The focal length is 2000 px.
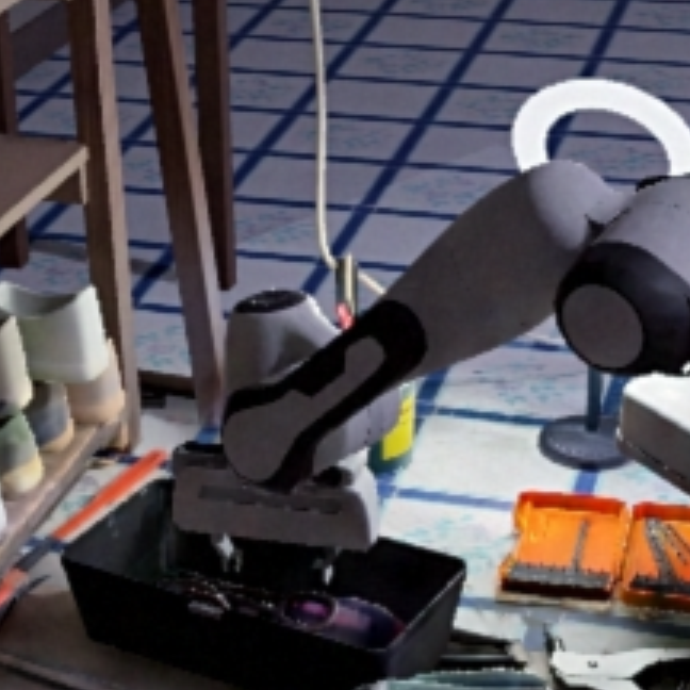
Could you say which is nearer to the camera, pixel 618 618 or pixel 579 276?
pixel 579 276

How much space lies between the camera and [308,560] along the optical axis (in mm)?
2179

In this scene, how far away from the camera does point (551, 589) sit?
7.251 ft

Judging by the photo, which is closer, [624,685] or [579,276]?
[579,276]

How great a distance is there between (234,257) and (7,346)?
0.86 metres

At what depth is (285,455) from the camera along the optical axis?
1.71 metres

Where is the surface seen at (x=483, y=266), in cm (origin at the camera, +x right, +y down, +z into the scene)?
(10.9, -6.1, 157.2)

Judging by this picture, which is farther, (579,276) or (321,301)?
(321,301)

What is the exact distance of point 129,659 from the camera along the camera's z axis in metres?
2.11

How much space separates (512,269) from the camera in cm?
155.9

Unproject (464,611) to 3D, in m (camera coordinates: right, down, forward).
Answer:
(0.132, 0.294, 2.193)

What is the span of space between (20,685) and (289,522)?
14.75 inches

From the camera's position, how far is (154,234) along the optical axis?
3211 mm

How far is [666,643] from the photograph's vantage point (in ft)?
7.00

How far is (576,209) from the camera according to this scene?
153.6 centimetres

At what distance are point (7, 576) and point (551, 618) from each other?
61.2 cm

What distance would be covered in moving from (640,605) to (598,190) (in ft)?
2.51

